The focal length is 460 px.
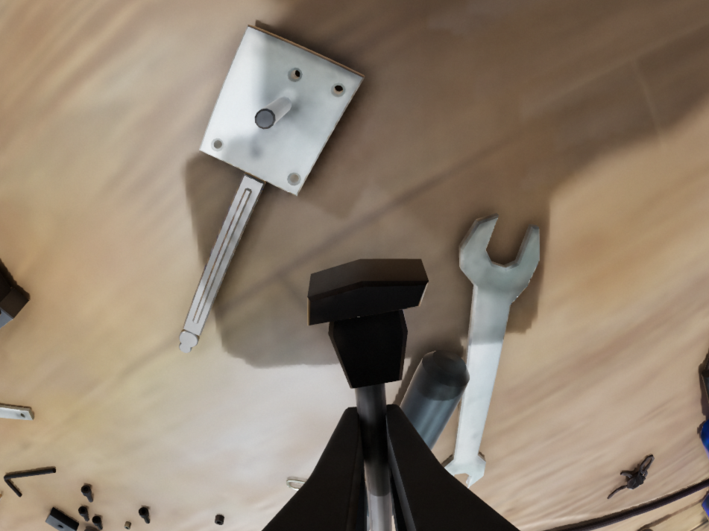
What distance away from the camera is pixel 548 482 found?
19.1 centimetres

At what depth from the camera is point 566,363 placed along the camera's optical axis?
0.516 ft

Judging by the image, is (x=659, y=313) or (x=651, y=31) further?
(x=659, y=313)

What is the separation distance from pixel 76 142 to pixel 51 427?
13.1 cm

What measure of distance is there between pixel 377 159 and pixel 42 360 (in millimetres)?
147

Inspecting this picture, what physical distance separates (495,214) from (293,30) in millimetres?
76

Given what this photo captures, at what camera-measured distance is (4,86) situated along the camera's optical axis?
0.10 m

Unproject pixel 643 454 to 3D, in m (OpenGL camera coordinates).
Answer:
(0.150, -0.096, -0.189)

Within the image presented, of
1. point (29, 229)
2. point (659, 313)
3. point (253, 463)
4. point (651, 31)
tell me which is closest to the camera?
point (651, 31)

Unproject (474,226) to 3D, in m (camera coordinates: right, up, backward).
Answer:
(0.035, 0.012, -0.129)

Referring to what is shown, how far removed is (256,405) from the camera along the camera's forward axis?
0.16 m

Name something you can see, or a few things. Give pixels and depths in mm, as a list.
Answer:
- open end wrench (486, 346): 147 mm

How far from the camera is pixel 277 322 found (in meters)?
0.14

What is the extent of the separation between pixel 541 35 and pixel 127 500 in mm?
256

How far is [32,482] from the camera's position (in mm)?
184

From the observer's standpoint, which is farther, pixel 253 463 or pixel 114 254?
pixel 253 463

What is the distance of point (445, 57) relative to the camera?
4.35 inches

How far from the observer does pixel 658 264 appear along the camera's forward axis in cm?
14.0
